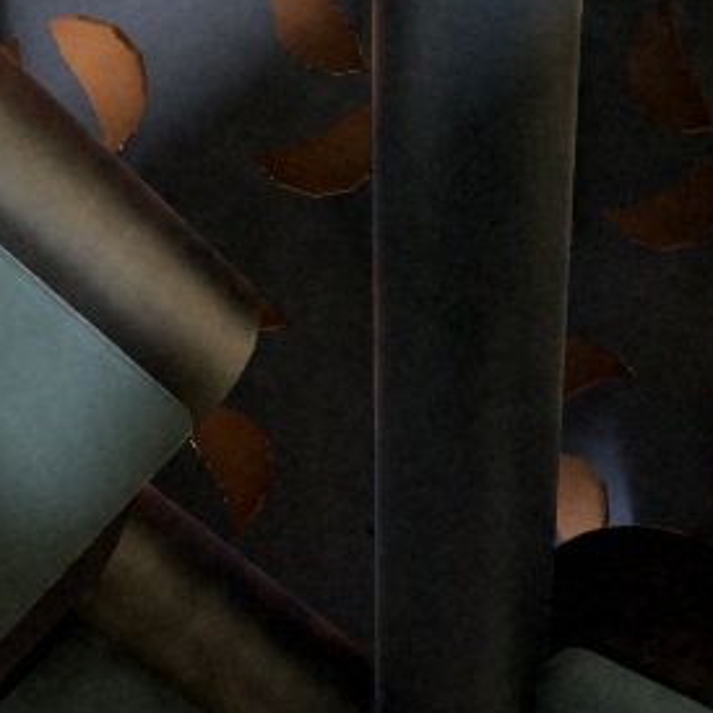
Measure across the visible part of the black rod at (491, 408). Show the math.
Real size ≈ 1.2 cm
Edges: (374, 408), (561, 408)
Size in pixels = 561 - 374 = 187 px
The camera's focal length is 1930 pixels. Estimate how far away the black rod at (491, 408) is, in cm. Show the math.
Depth = focal length · real size / size in pixels = 1930 · 1.2 / 187 = 12.4 cm
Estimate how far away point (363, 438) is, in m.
0.20
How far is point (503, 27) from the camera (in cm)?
10.8
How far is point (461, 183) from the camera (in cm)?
11.3
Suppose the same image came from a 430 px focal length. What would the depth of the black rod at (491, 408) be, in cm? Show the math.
Depth = focal length · real size / size in pixels = 430 · 1.2 / 187 = 2.8 cm
